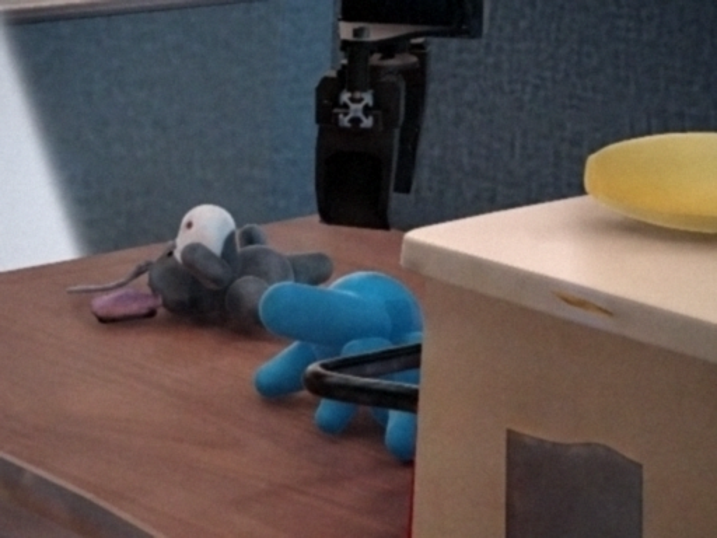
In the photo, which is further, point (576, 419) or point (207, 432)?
point (207, 432)

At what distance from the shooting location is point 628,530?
2.168 ft

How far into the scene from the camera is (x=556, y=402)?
0.674 meters

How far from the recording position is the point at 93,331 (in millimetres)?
957

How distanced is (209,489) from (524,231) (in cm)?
14.9

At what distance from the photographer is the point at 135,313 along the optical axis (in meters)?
0.967

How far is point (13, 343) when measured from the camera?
935 mm

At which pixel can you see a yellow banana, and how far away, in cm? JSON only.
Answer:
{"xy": [671, 170], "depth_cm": 69.3}

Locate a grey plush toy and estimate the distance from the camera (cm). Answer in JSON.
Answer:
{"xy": [212, 279], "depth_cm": 95.1}

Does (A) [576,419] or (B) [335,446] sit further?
(B) [335,446]

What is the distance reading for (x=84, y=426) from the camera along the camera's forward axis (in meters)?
0.843

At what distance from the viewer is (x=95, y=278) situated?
3.392ft

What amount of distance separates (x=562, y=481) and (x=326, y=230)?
18.58 inches

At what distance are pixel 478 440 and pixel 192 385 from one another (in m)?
0.218

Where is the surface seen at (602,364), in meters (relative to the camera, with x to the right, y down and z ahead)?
(0.064, 0.025, 0.660)

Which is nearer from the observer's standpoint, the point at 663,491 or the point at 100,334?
the point at 663,491

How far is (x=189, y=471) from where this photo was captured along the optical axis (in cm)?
80.4

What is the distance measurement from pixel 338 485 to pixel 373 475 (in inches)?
0.62

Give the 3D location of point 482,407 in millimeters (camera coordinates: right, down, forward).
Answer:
(34, 38, 695)

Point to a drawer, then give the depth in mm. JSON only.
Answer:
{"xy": [347, 388], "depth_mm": 759}
